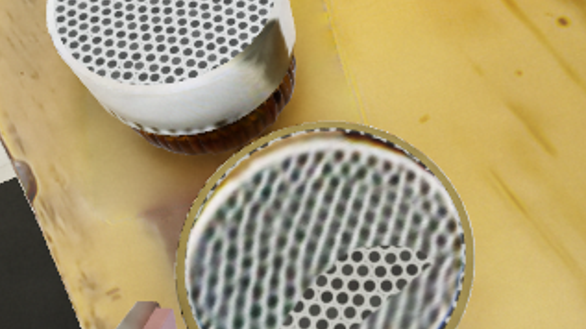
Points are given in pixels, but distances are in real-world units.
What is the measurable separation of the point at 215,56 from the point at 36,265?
2.042ft

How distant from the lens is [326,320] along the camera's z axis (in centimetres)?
15.7

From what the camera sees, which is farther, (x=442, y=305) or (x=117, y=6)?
(x=117, y=6)

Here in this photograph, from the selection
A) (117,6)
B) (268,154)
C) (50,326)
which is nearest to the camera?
(268,154)

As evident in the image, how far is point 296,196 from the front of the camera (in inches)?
6.84

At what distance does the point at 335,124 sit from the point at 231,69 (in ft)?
0.142

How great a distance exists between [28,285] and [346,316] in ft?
2.182

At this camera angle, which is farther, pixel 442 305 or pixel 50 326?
pixel 50 326

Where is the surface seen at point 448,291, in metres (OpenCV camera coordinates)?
(0.041, 0.033, 0.155)

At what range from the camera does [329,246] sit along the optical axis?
0.166 m

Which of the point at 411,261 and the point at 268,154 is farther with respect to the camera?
the point at 268,154

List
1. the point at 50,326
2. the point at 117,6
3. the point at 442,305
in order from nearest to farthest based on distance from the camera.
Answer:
1. the point at 442,305
2. the point at 117,6
3. the point at 50,326

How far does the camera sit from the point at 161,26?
0.701ft

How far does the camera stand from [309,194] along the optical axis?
173 mm

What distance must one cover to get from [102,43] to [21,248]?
2.021 ft

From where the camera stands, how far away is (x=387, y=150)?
6.92 inches

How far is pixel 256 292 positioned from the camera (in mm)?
163

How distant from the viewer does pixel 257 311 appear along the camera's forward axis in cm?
16.1

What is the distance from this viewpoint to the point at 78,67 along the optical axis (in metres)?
0.210

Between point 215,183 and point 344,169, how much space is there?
3.7 centimetres

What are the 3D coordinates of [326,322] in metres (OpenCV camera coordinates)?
(0.009, 0.041, 0.157)

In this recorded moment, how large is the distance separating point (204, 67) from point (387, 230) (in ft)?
0.274

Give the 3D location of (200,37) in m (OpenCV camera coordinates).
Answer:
(-0.030, -0.042, 0.210)
